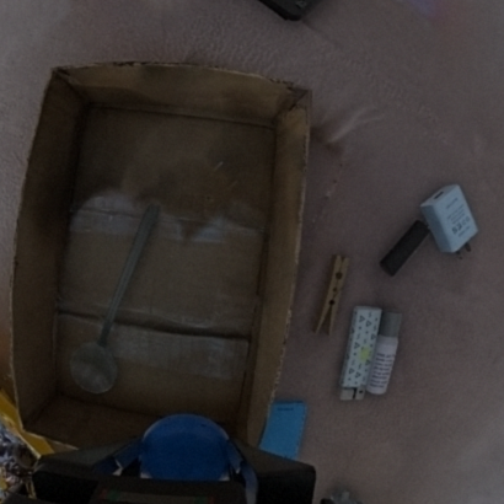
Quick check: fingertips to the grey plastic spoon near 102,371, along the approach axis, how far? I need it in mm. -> 99 millimeters
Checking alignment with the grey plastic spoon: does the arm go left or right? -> left
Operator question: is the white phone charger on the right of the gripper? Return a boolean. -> true
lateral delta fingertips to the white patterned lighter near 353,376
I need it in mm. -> 132 millimeters to the right
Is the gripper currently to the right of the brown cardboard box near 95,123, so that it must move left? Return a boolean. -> true
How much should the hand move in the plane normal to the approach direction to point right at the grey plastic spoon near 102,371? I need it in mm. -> 75 millimeters to the left; 10 millimeters up
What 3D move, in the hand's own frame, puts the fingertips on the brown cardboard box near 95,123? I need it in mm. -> 81 millimeters to the left; 214 millimeters up; 84 millimeters forward
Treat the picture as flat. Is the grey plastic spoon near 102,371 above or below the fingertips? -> above
